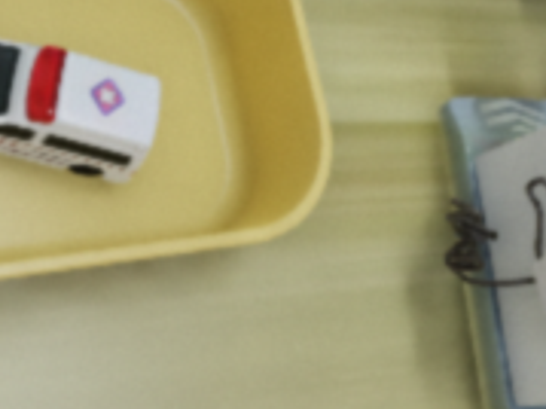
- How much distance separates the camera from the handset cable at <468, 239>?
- 0.51 m.
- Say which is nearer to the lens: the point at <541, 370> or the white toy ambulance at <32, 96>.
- The white toy ambulance at <32, 96>.
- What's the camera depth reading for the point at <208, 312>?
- 0.47 m.
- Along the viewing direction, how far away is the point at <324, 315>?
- 0.50 m.
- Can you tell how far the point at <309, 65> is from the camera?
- 0.45 m.
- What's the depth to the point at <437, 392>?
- 0.52 m.
